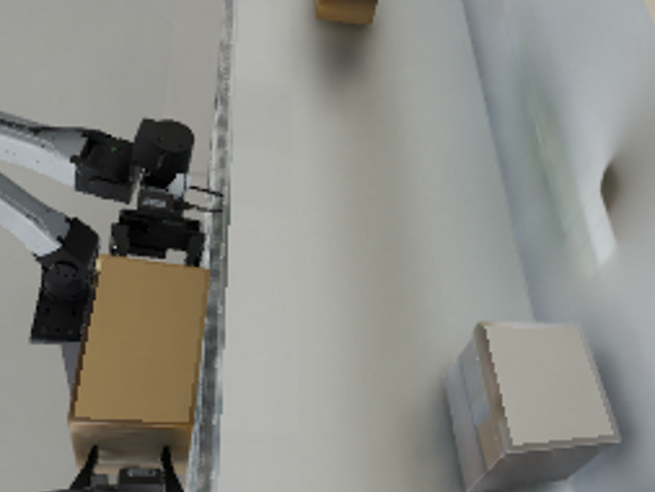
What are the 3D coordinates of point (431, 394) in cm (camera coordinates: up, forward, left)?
(-16.6, 77.4, -12.2)

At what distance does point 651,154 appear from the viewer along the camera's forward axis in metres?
0.687

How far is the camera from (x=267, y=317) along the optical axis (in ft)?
2.623

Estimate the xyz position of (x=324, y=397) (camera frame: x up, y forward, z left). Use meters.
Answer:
(-0.161, 0.751, -0.006)

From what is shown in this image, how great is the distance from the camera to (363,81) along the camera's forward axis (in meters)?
1.077

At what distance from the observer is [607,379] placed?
0.718 metres

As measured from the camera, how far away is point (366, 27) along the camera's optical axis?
115.8 cm

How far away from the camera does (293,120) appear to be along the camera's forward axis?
997 mm

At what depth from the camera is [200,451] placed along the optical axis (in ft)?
3.626

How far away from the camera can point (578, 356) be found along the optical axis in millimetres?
699
